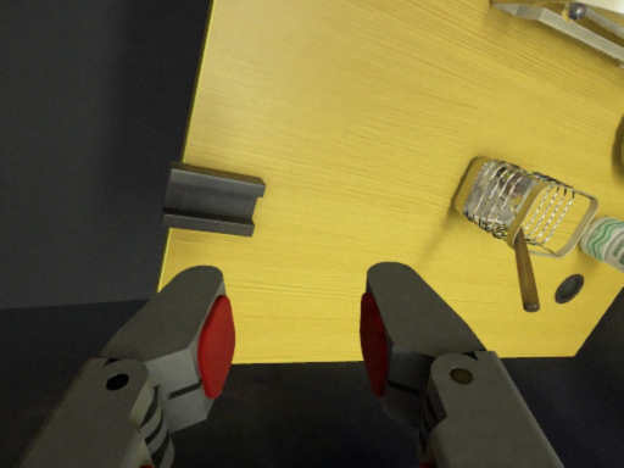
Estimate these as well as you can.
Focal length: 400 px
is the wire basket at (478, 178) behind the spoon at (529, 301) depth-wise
yes

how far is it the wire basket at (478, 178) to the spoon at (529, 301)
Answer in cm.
about 16.8 centimetres

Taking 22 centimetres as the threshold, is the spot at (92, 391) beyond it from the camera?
no

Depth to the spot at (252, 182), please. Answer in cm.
about 37.6 centimetres

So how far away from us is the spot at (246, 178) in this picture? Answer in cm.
about 38.1 centimetres

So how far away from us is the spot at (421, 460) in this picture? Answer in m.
about 0.124 metres

